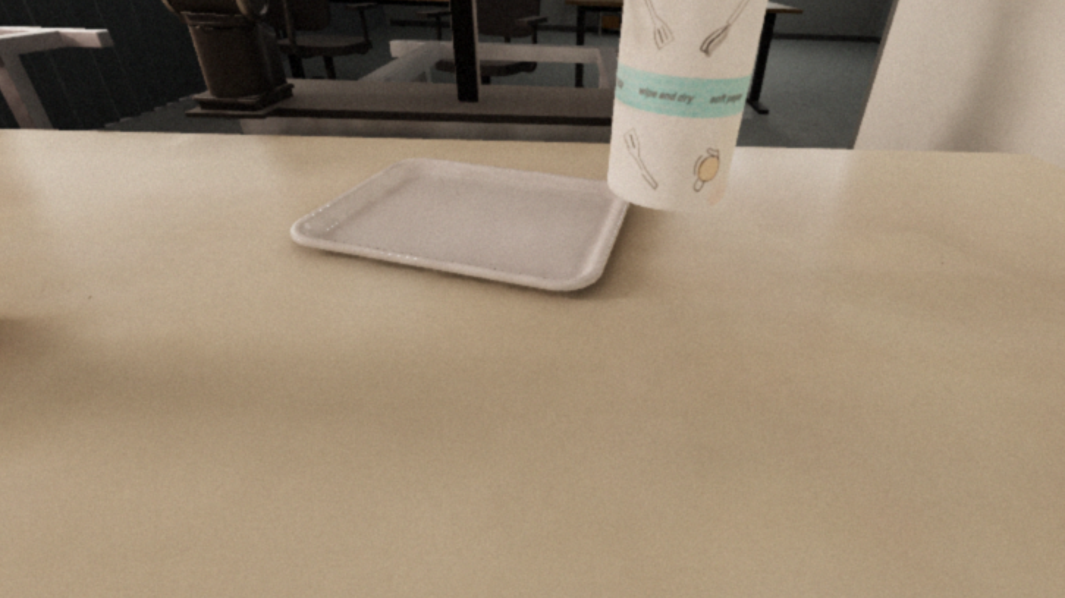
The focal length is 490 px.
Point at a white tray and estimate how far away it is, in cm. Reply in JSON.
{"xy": [481, 201], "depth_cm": 48.1}
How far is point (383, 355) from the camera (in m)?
0.30
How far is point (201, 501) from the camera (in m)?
0.21
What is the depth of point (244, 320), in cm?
31.9
